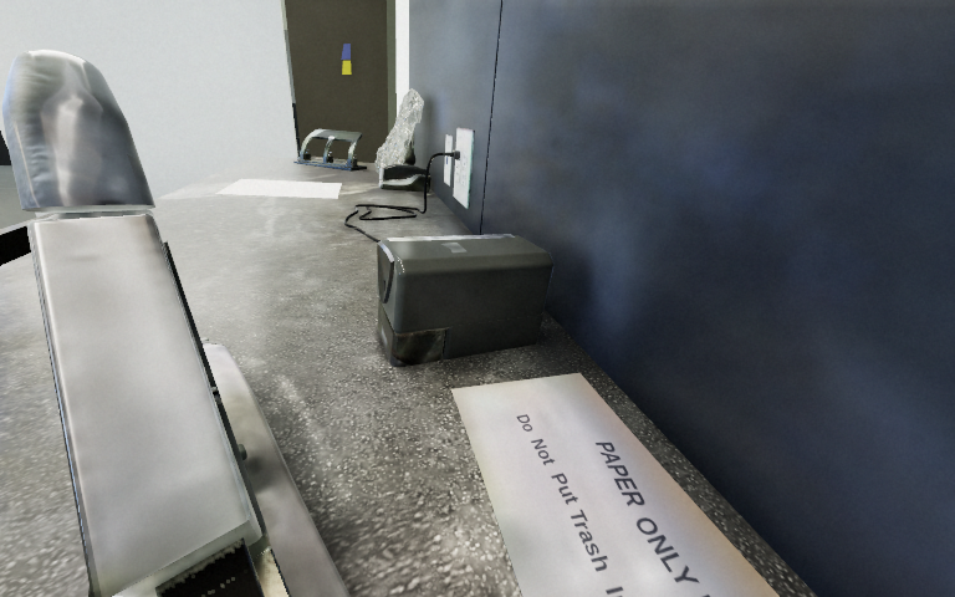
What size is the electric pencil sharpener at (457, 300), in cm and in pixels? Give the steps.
Physical size ~ 15.7 cm
Opposite edges: (378, 303), (546, 297)
Size in the image = sqrt((546 - 378)**2 + (303 - 297)**2) = 168 px
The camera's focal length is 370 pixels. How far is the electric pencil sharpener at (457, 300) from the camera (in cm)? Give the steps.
Depth = focal length * physical size / size in the image = 370 * 15.7 / 168 = 34.6 cm
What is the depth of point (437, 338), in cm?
32.9
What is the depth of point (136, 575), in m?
0.090
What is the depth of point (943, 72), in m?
0.140
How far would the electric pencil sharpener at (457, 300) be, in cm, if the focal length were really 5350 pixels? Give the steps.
Depth = focal length * physical size / size in the image = 5350 * 15.7 / 168 = 500.0 cm
